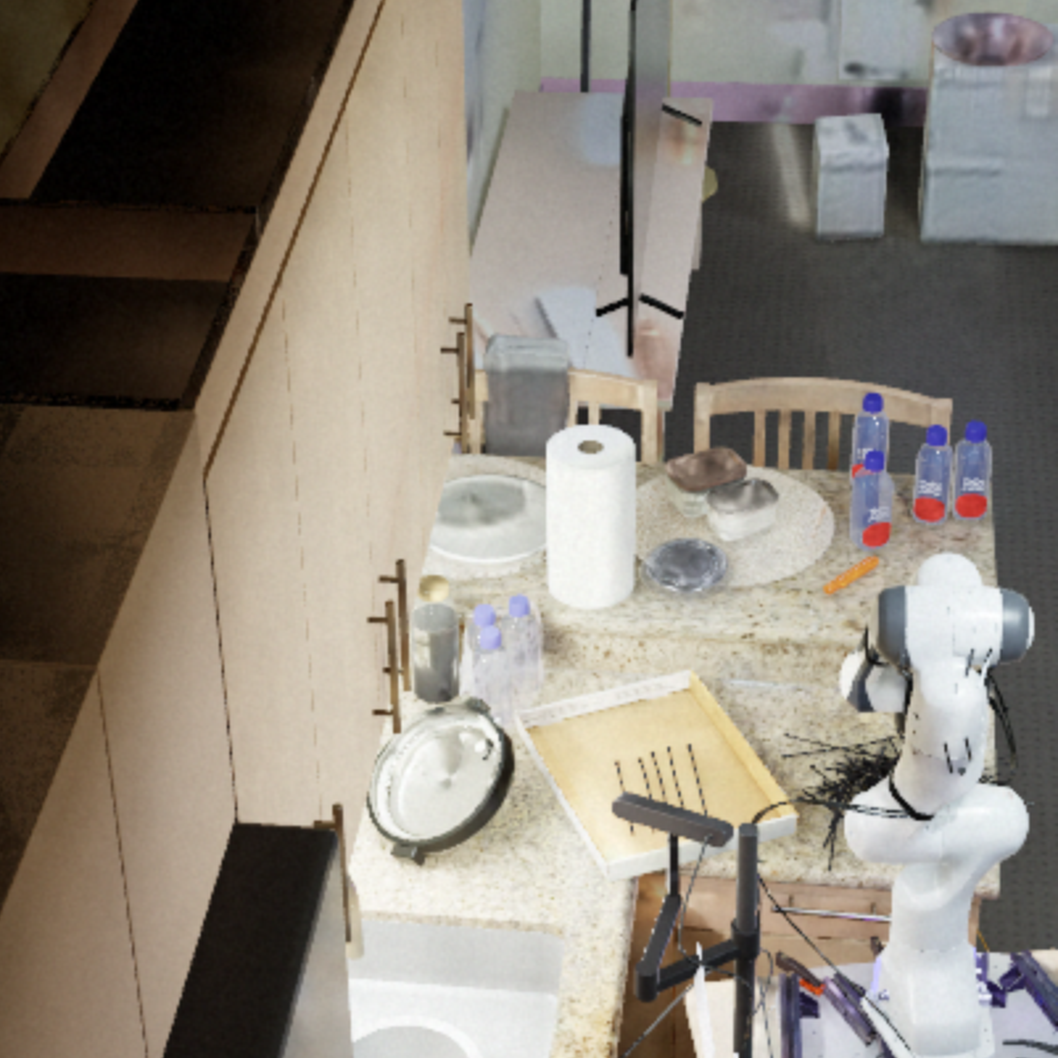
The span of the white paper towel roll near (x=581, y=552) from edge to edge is 0.5 feet.
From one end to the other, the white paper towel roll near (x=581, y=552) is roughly 1.0 feet.
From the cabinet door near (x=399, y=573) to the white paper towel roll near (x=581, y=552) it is 3.6 feet.
